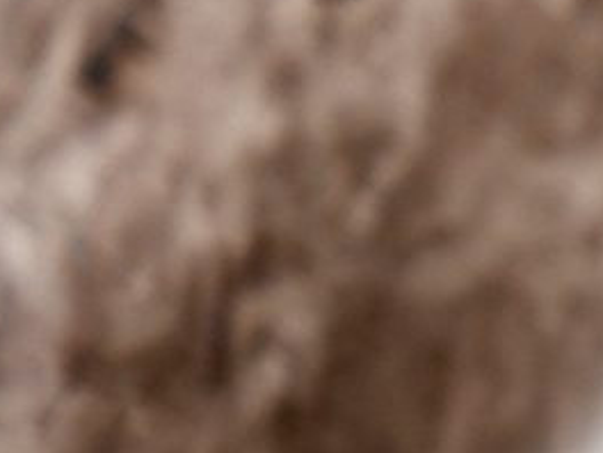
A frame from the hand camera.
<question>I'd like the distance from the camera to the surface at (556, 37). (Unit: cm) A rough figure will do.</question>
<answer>7 centimeters</answer>
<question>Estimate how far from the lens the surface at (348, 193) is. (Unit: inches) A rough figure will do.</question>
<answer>3 inches</answer>
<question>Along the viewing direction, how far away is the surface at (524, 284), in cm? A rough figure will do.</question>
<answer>8 centimeters</answer>
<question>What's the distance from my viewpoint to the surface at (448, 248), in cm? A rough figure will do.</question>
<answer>8 centimeters</answer>
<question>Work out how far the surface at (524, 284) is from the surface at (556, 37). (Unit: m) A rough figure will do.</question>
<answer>0.01 meters</answer>
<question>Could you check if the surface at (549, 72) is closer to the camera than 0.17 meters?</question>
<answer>yes</answer>
